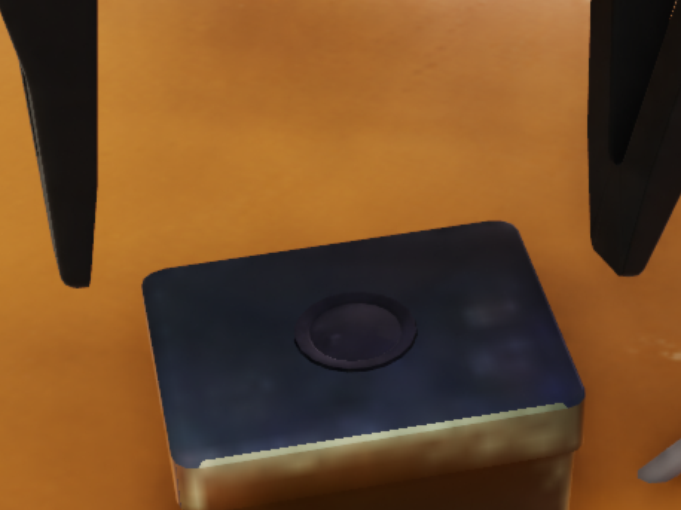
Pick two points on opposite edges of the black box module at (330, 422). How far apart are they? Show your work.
True size ≈ 5.3 cm
Edge pixels: (168, 451), (581, 380)
Apparent size = √((581 − 168)² + (451 − 380)²) = 419 px
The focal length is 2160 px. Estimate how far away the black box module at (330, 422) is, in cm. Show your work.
Depth = focal length × true size ÷ apparent size = 2160 × 5.3 ÷ 419 = 27.3 cm
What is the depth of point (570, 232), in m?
0.35
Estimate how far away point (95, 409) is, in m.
0.32
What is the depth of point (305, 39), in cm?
40.3
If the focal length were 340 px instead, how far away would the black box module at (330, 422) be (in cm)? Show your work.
Depth = focal length × true size ÷ apparent size = 340 × 5.3 ÷ 419 = 4.3 cm
